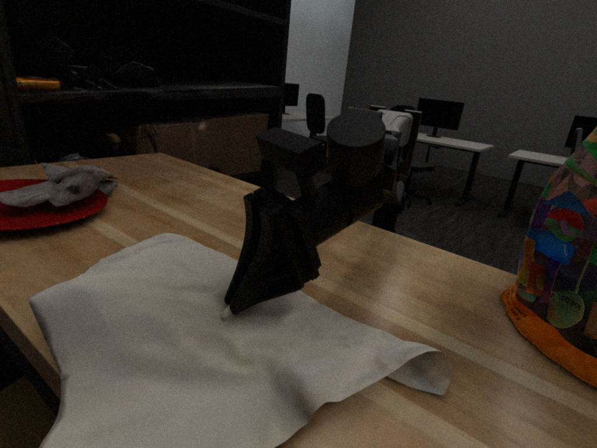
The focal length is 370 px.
line length the point at (116, 311) to the grey cloth at (53, 192)	43.5 cm
lens-to-point at (387, 287) distance	54.2 cm
camera-to-grey cloth at (53, 192) distance	64.9 cm
the point at (315, 378) observed depth	31.3 cm
camera-to-point at (365, 122) distance	36.6 cm
closer to viewer the point at (495, 284) vs the point at (19, 319)	The point at (19, 319)
measured depth of the point at (116, 311)	33.1 cm
